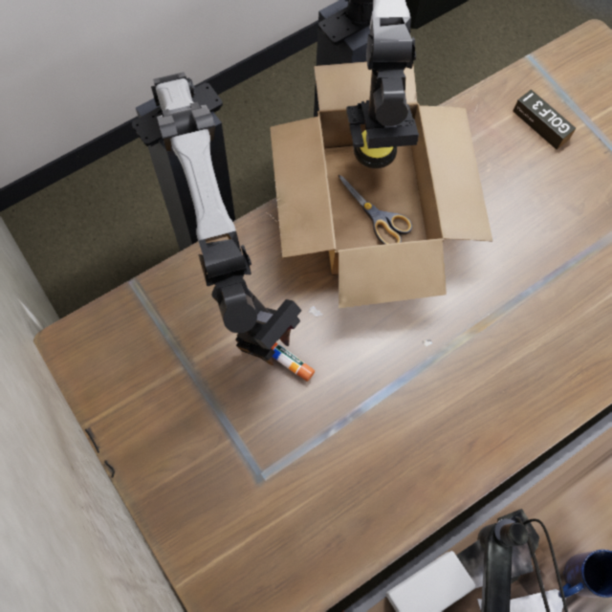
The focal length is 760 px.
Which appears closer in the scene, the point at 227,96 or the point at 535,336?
the point at 535,336

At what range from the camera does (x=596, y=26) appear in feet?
5.92

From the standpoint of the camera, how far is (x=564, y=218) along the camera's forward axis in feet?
5.30

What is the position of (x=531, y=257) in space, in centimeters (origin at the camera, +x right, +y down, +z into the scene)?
(47.0, -10.1, 158.0)

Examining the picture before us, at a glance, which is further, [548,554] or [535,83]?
[535,83]

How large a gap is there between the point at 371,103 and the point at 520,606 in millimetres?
963

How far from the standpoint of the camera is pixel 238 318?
1257 mm

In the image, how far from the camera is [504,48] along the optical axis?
2857 millimetres

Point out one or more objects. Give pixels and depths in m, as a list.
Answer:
- golf ball carton (557, 136): 1.642 m
- white flat box (420, 591): 1.345 m
- scissors (377, 215): 1.578 m

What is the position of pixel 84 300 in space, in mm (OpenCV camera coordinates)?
(-718, -17, 2455)

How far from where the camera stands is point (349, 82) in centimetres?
155.3

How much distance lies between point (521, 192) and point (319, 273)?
0.48 meters

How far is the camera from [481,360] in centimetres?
149.6

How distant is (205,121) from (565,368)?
2.747 feet

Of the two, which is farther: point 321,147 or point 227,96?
point 227,96

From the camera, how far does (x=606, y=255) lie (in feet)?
5.20

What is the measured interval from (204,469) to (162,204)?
1381 millimetres

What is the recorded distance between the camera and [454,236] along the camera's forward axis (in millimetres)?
1447
